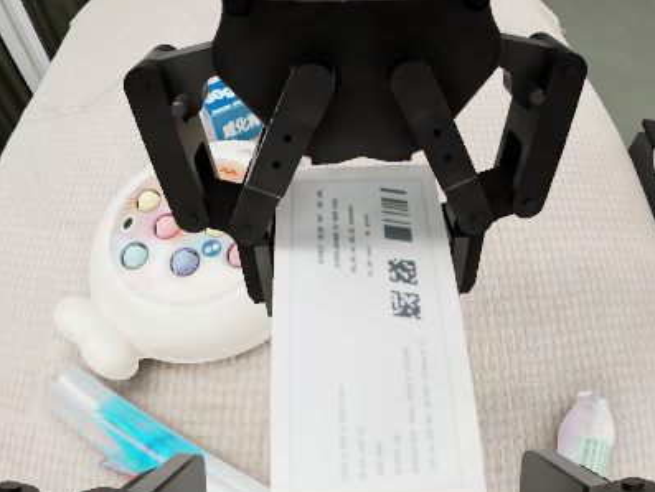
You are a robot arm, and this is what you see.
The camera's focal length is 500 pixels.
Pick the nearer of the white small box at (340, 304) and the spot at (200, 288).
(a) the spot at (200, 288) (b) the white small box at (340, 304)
(b) the white small box at (340, 304)
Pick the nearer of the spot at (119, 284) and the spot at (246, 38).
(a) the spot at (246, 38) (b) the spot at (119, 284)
(a) the spot at (246, 38)
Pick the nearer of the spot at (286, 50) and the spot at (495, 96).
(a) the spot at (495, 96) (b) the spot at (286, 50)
(b) the spot at (286, 50)
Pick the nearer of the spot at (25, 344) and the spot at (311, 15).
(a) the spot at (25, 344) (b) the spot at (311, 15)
(b) the spot at (311, 15)
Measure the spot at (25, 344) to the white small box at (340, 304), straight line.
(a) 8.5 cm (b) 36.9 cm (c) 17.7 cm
(b) 36.9 cm
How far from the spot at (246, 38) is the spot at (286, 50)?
1.1 cm.
